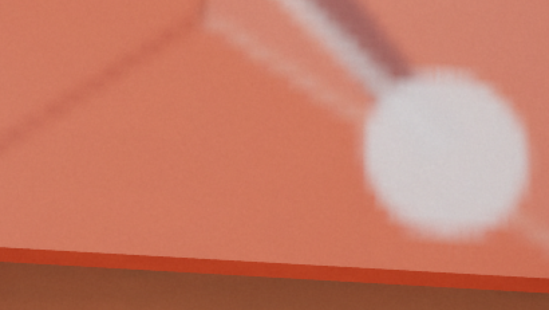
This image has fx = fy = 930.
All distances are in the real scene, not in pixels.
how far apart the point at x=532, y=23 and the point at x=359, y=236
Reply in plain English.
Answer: The estimated distance from the point at x=359, y=236 to the point at x=532, y=23 is 2.0 cm.
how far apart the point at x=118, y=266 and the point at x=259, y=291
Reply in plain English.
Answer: The estimated distance from the point at x=259, y=291 to the point at x=118, y=266 is 1.1 cm.
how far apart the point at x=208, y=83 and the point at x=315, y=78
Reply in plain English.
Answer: The estimated distance from the point at x=315, y=78 to the point at x=208, y=83 is 0.7 cm.
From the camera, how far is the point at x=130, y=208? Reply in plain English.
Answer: The point at x=130, y=208 is at a depth of 6.0 cm.
